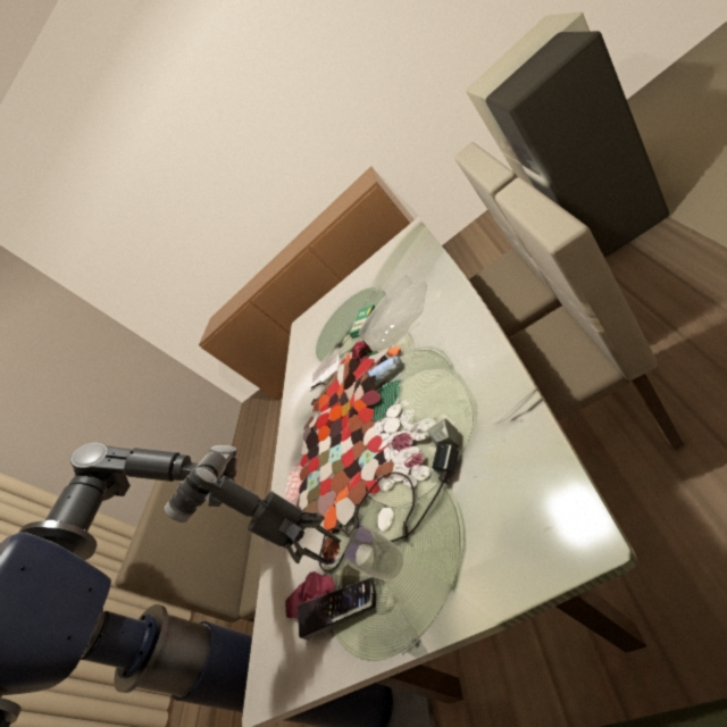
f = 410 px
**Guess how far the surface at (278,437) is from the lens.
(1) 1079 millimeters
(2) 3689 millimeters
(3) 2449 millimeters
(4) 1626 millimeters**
(4) 1626 millimeters

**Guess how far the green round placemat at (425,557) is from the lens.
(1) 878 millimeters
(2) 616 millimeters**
(1) 878 millimeters

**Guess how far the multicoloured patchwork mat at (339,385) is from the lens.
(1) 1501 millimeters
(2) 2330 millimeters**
(1) 1501 millimeters

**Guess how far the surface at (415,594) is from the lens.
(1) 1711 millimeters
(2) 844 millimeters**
(2) 844 millimeters

